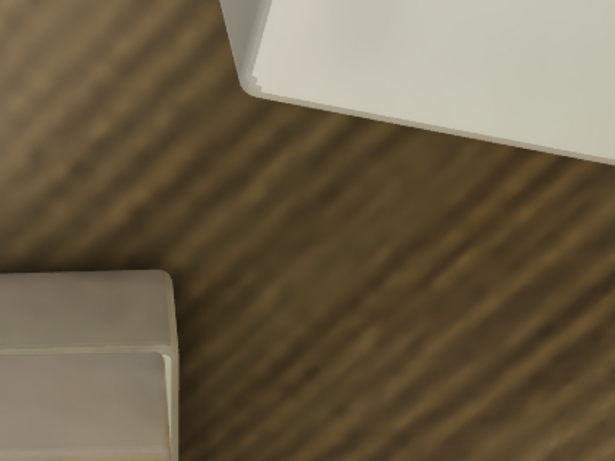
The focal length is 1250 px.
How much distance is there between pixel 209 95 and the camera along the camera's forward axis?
0.394 feet

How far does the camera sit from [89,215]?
0.409ft

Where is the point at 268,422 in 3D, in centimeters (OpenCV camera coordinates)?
(-0.4, 2.2, 14.1)

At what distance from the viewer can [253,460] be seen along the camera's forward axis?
143 millimetres

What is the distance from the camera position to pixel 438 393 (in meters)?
0.142

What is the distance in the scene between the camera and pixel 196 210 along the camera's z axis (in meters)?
0.126

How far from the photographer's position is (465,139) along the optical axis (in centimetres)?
12.6

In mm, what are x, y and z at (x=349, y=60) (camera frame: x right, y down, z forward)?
(2, -8, 57)

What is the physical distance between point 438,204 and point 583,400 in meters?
0.032

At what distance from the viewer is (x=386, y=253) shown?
13.2cm

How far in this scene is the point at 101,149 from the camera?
4.77 inches

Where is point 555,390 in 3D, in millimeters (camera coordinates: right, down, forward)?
(27, 18, 144)

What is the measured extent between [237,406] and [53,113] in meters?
0.041

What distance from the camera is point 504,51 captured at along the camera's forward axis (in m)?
0.058
